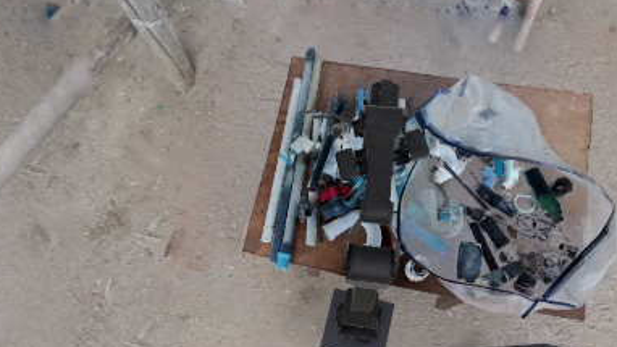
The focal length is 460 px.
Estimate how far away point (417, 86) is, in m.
1.21
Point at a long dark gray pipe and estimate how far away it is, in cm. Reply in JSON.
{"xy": [288, 173], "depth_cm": 115.3}
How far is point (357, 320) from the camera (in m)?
0.90
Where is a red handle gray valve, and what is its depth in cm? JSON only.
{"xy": [335, 210], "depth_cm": 108.6}
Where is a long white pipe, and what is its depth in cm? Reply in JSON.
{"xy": [278, 179], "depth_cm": 114.5}
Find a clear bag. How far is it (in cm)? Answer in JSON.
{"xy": [590, 225], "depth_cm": 101.5}
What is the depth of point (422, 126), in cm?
97.8
